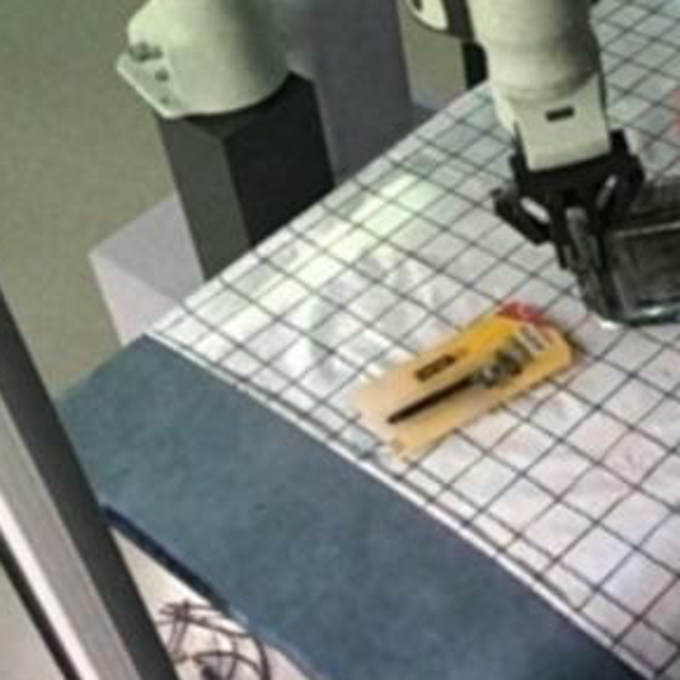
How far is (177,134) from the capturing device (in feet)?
5.41

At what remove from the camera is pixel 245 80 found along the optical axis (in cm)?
156.2

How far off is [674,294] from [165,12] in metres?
0.67

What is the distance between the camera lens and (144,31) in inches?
62.50

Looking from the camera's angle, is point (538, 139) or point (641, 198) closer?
point (538, 139)

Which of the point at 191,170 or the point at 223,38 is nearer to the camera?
the point at 223,38

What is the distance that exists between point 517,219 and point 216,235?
63.2cm

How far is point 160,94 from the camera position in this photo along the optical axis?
160.5 cm

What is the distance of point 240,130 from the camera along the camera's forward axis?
157.9 cm

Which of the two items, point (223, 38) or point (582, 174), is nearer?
point (582, 174)

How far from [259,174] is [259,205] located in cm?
4.0

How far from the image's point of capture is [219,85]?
155.8 centimetres

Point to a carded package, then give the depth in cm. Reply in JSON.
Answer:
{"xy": [470, 369], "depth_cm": 120.8}

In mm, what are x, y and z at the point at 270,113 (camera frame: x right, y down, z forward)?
(-79, -259, 1599)

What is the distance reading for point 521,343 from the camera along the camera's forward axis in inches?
48.85

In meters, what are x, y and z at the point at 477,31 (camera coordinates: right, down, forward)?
(0.105, -0.237, 1.068)

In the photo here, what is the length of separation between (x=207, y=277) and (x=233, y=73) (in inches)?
14.08

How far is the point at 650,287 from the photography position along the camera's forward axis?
3.934 ft
